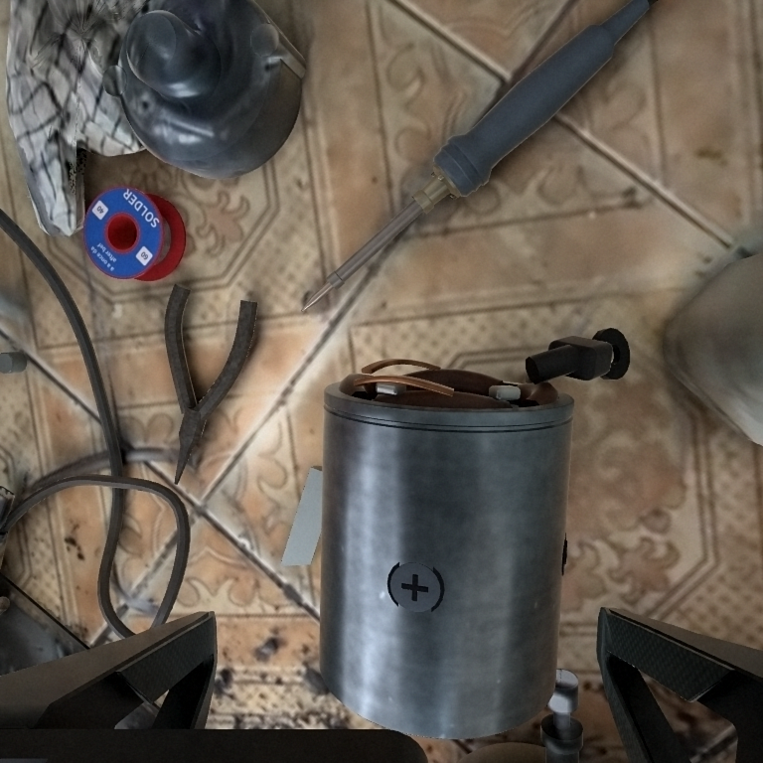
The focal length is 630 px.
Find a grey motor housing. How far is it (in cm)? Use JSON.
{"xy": [416, 582], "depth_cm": 18.2}
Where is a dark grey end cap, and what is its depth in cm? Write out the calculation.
Pixel: (196, 65)
Edge pixels: (144, 146), (271, 18)
Size in pixels = √((271 − 144)² + (146 − 18)²) = 180 px
Physical size ≈ 9.3 cm
Depth = focal length × physical size / size in pixels = 630 × 9.3 / 180 = 32.5 cm
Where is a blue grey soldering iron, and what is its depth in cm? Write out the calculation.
Pixel: (559, 70)
Edge pixels: (454, 135), (490, 171)
Size in pixels = √((490 − 454)² + (171 − 135)²) = 51 px
Physical size ≈ 2.5 cm
Depth = focal length × physical size / size in pixels = 630 × 2.5 / 51 = 30.9 cm
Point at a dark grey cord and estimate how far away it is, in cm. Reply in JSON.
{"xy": [63, 297], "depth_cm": 35.3}
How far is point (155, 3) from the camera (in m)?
0.32
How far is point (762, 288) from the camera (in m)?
0.26
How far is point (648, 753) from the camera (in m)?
0.13
